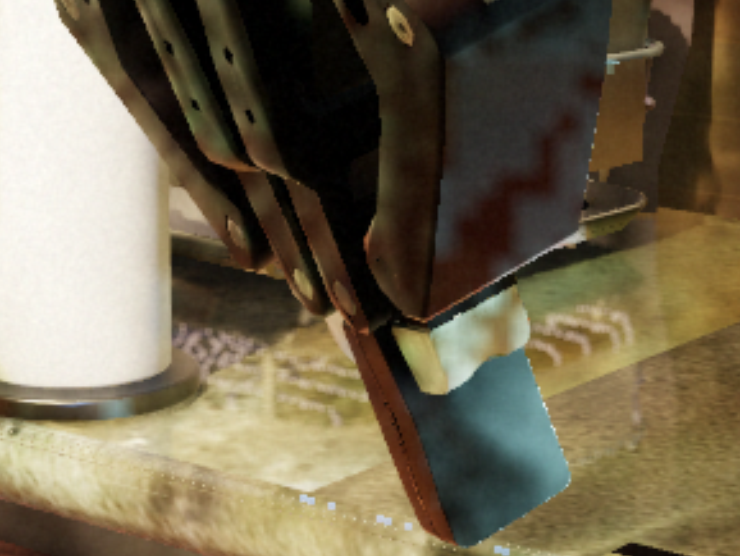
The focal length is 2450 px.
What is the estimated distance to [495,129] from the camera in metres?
0.299

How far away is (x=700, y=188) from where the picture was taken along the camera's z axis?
1.603 meters

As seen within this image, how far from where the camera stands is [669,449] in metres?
1.094

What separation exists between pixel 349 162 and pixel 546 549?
0.648 m

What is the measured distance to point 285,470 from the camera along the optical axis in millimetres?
1060

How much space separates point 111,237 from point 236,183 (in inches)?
30.09

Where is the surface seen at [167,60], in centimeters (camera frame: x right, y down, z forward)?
(-2.9, -3.1, 34.7)

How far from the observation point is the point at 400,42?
0.288m

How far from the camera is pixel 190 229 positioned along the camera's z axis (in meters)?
1.478

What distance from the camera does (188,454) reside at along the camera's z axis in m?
1.080

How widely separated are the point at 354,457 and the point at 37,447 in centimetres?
14.6

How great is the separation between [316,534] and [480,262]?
2.295 ft

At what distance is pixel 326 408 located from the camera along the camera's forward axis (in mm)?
1153

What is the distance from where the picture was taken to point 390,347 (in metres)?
0.347

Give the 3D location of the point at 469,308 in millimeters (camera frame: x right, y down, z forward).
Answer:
(14, 4, 339)

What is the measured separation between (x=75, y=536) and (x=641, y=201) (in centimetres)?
50.2

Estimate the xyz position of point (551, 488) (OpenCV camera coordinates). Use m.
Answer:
(0.027, 0.031, 0.363)
